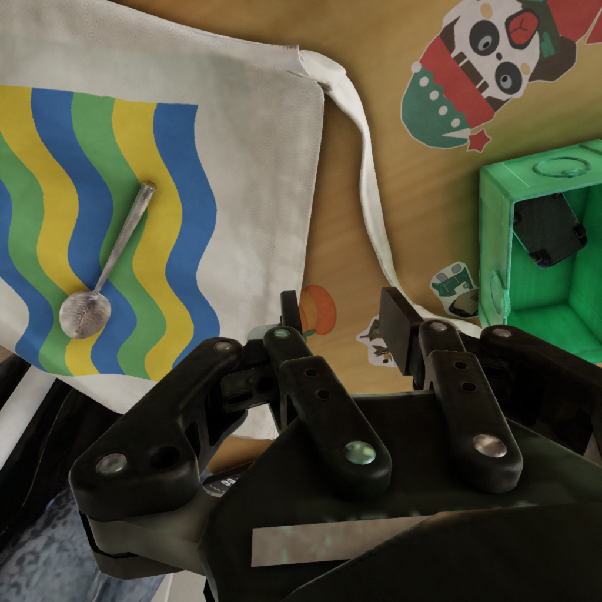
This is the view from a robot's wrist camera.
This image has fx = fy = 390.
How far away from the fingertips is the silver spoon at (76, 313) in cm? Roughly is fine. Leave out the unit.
24
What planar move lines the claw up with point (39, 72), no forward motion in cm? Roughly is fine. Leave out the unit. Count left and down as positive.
[+15, -10]
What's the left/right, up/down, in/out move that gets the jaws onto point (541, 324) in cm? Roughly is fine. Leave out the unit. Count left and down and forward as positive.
[-17, +6, +9]
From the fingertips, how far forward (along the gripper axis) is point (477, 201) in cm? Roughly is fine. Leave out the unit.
10
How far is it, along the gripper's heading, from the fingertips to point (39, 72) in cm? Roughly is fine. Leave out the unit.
9
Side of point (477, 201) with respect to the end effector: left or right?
right
